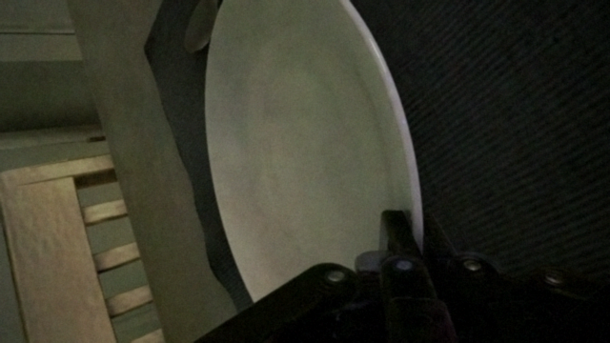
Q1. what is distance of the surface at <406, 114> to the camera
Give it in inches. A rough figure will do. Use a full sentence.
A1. In camera coordinates, the surface at <406, 114> has a depth of 8 in.

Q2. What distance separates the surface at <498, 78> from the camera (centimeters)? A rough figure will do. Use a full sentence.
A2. The distance from the camera to the surface at <498, 78> is 17 cm.

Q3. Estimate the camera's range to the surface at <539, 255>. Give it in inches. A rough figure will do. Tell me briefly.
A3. The surface at <539, 255> sits 7 in from the camera.

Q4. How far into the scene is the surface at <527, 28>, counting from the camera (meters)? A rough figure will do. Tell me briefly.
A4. The surface at <527, 28> sits 0.16 m from the camera.

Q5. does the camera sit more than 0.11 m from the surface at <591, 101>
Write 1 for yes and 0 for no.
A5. 1

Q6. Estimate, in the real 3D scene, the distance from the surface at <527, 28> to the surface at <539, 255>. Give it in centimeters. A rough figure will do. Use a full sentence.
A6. The actual distance between the surface at <527, 28> and the surface at <539, 255> is close to 8 cm.

